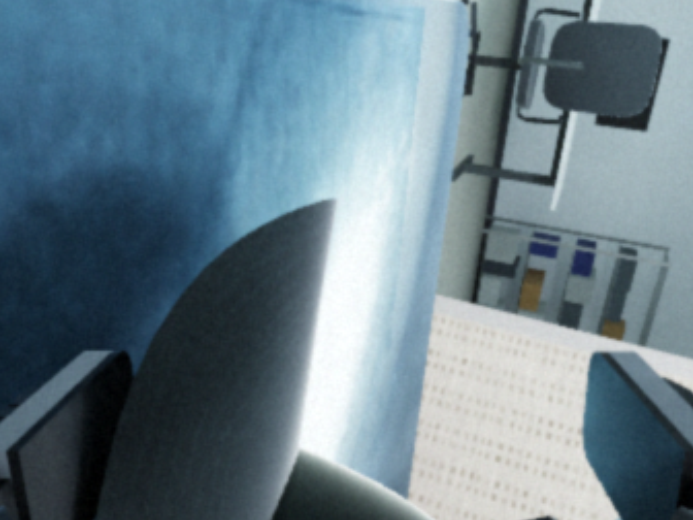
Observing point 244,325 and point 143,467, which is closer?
point 143,467

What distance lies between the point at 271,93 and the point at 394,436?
41.4 cm

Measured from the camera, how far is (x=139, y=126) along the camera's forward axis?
17.2 centimetres

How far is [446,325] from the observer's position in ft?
4.056

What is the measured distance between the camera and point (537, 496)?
42.81 inches

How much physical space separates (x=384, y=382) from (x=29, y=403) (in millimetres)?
414

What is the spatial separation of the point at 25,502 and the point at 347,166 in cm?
25.6

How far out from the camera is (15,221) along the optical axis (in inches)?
5.55

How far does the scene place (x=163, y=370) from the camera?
10.9 cm

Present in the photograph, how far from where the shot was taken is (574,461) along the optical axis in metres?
1.092

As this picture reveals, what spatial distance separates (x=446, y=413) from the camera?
1.177m

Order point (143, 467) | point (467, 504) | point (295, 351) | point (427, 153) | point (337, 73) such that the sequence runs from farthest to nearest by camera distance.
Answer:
point (467, 504), point (427, 153), point (337, 73), point (295, 351), point (143, 467)

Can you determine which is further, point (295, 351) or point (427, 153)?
point (427, 153)

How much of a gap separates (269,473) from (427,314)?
18.44 inches

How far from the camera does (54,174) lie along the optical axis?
0.149 metres

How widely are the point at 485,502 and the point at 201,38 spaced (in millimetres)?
1083

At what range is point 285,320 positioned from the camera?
0.149m

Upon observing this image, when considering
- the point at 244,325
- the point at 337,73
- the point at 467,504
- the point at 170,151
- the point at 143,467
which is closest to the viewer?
the point at 143,467

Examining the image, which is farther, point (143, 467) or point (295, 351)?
point (295, 351)

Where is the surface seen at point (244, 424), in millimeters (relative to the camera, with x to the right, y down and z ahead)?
(-22, 35, 135)

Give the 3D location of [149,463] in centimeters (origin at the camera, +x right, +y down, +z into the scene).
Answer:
(-3.3, 3.4, 10.7)

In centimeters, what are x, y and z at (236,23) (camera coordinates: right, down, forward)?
(-3.4, -7.4, 20.6)

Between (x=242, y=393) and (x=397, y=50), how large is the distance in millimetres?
276
